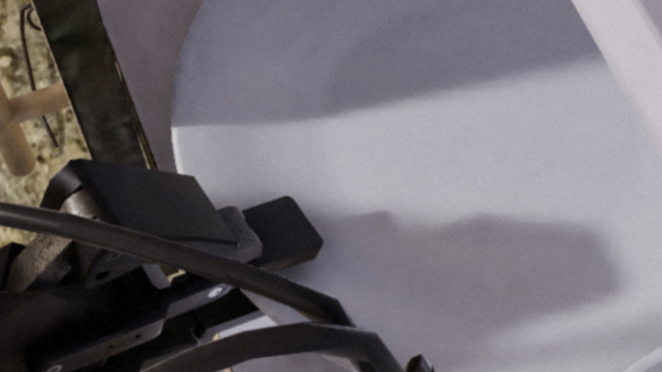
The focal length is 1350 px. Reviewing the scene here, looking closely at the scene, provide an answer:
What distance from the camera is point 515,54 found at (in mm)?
503

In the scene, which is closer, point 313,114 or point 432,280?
point 432,280

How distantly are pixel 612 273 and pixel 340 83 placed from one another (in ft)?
0.392

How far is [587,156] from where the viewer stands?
1.579 feet

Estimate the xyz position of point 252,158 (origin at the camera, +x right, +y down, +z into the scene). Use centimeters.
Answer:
(-2.7, -1.0, 47.0)

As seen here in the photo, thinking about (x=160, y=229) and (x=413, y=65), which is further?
(x=413, y=65)

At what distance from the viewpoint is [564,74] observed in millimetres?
499

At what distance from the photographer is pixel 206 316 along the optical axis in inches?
17.25

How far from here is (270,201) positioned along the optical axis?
44.0 centimetres

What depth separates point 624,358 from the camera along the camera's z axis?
0.428 m

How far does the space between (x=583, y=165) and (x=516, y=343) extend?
7.9 centimetres

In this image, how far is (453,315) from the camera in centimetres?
44.4

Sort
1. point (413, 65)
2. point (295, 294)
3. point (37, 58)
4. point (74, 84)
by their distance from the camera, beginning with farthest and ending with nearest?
point (37, 58) > point (413, 65) > point (74, 84) > point (295, 294)

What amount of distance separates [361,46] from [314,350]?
0.271m

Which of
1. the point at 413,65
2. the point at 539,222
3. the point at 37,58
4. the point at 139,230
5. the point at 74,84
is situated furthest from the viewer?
the point at 37,58

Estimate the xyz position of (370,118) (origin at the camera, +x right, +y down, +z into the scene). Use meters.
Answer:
(0.014, -0.024, 0.487)

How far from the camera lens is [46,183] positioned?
1.257 metres

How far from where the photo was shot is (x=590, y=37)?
50.7 cm

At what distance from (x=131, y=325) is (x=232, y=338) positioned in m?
0.151

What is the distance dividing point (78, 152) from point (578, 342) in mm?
899

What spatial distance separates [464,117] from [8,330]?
0.196m

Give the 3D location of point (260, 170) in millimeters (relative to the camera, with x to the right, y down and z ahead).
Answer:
(-24, -5, 468)

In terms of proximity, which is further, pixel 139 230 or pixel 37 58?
pixel 37 58
